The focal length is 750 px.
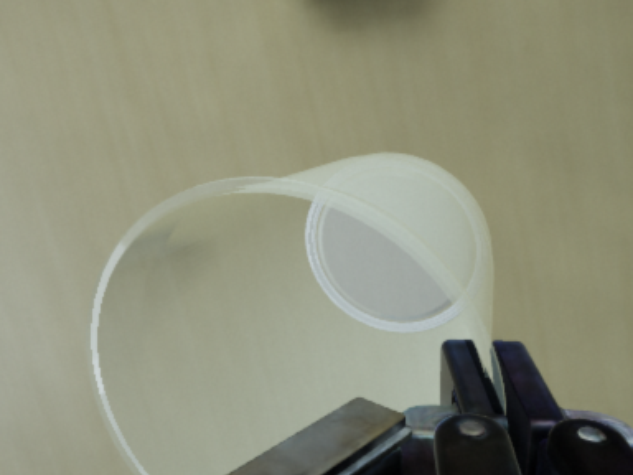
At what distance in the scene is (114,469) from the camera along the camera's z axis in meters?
0.367

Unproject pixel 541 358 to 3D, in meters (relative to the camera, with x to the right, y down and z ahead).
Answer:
(0.086, 0.047, 0.292)

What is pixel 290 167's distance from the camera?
30.0 cm

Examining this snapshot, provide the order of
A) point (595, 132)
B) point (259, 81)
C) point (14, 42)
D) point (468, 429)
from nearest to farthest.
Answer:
point (468, 429), point (595, 132), point (259, 81), point (14, 42)

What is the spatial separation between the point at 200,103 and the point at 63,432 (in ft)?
0.601

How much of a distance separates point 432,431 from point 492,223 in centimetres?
16.2

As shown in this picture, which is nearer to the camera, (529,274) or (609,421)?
(609,421)

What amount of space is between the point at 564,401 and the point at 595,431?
0.594ft

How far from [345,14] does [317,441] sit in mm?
201

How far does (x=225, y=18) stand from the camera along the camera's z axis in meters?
0.291

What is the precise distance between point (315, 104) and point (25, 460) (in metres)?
0.241

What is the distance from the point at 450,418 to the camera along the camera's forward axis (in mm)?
125

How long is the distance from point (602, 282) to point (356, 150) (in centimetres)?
10.3

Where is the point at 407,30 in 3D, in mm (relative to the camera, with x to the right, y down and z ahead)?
(33, -75, 274)

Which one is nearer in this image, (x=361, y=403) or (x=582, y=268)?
(x=361, y=403)

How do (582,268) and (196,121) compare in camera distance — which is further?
(196,121)

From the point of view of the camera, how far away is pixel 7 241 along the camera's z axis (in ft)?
1.144

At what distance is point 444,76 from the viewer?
10.80 inches

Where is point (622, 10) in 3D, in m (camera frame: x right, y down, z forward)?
(0.101, -0.075, 0.253)

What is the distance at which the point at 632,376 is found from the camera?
284mm

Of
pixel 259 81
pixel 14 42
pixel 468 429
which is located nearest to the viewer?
pixel 468 429

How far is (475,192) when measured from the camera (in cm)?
28.2

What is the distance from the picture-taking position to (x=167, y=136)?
311 millimetres
